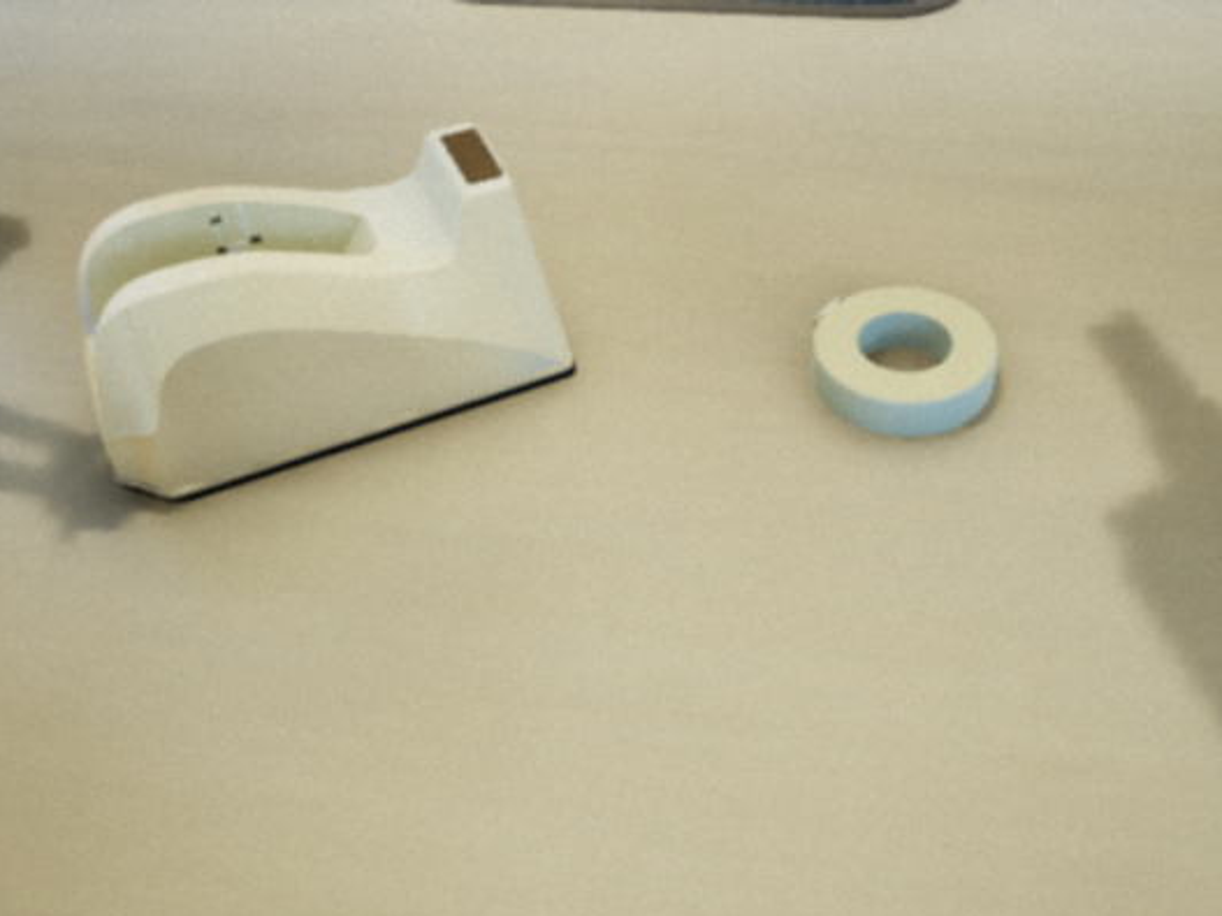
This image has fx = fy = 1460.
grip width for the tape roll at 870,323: 46 millimetres
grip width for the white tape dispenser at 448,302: 68 millimetres
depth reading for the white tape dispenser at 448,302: 355 millimetres
